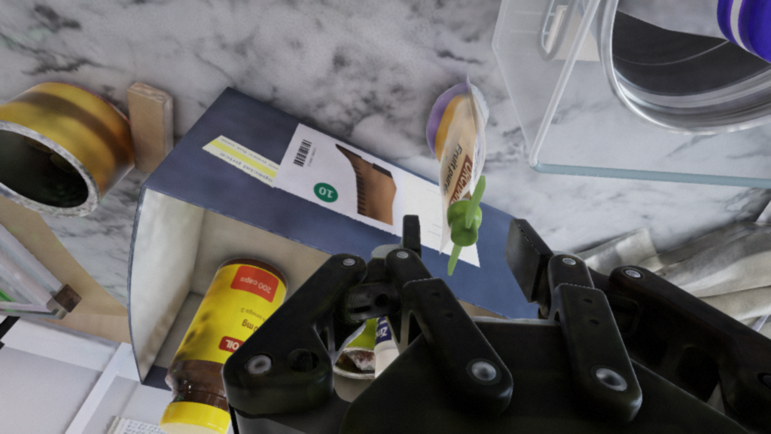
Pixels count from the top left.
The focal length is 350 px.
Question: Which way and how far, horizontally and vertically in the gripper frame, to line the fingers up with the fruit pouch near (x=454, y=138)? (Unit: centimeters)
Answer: Move the gripper 0.2 cm right and 3.5 cm up.

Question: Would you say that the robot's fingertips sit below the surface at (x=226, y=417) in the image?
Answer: No.

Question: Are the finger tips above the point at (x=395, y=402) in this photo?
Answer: Yes.

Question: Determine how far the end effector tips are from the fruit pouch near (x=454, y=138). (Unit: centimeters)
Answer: Approximately 6.5 cm.

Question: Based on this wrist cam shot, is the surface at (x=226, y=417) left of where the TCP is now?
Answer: Yes.

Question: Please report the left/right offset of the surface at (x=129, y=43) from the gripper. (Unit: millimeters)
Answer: Around 215 mm left.

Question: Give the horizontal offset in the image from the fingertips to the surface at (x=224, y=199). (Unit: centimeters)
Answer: Looks like 12.4 cm left.

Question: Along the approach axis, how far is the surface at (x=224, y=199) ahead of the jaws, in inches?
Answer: 0.8 in.

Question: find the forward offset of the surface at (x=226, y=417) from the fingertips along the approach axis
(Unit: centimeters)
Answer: 5.3 cm or so.

